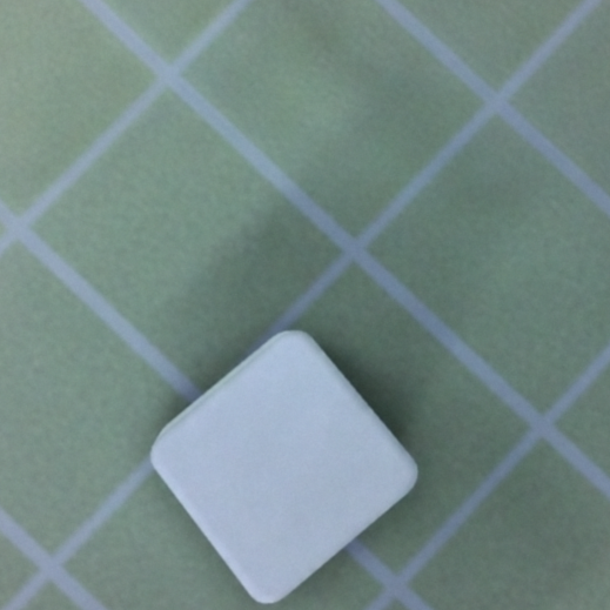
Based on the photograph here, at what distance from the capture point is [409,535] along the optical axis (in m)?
0.256

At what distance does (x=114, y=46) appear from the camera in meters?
0.264

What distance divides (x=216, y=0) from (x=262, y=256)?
1.93 inches

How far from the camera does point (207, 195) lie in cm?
26.2

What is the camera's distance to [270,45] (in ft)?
0.871

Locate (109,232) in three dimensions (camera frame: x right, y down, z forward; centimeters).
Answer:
(-3.6, -1.3, 26.0)

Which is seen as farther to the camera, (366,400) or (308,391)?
(366,400)

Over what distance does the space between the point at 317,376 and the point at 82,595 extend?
0.206ft

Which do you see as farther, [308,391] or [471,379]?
[471,379]

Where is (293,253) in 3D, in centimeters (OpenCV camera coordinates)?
(-0.2, -0.9, 26.1)

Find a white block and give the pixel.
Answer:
(279, 509)

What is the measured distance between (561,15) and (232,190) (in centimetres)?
7.1

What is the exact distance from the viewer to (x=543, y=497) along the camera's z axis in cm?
25.7

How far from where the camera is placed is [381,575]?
254mm

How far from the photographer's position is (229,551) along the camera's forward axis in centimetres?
22.3

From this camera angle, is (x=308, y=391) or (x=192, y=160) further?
(x=192, y=160)

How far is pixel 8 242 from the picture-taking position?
259 mm
